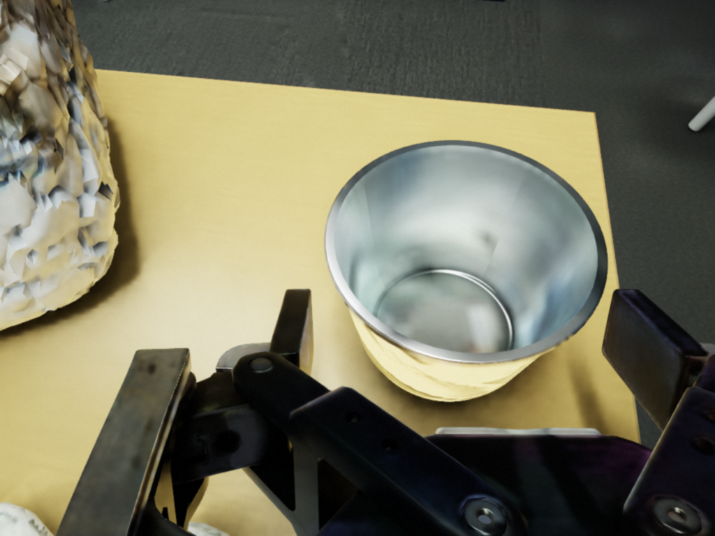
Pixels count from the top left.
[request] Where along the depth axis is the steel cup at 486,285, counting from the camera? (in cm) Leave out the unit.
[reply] 21.2
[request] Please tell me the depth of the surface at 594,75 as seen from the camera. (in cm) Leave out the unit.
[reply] 146.0
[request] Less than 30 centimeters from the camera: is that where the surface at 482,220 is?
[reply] Yes.
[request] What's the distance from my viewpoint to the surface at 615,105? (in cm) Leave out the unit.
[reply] 139.2
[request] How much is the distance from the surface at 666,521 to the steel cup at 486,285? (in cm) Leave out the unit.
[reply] 14.1
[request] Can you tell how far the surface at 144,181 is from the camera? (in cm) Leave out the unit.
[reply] 24.9
